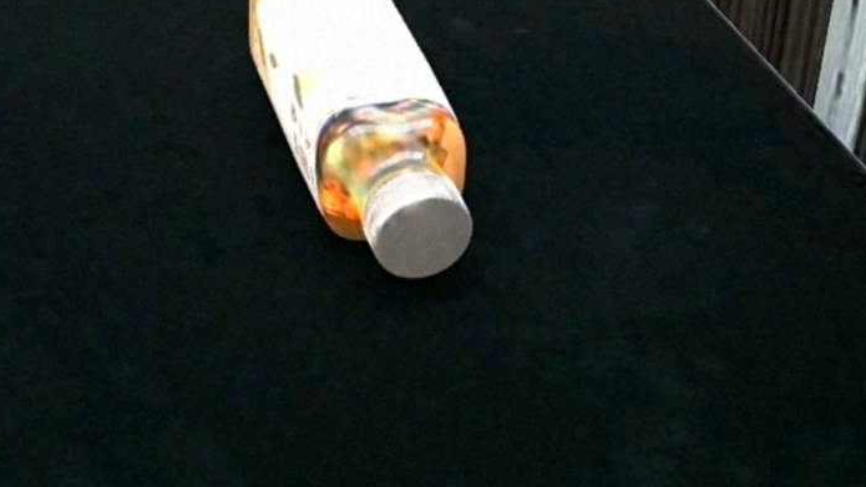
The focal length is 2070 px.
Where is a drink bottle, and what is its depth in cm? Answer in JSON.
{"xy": [352, 121], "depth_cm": 82.7}
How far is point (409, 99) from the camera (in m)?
0.84
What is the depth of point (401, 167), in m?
0.82
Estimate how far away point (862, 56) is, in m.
1.79
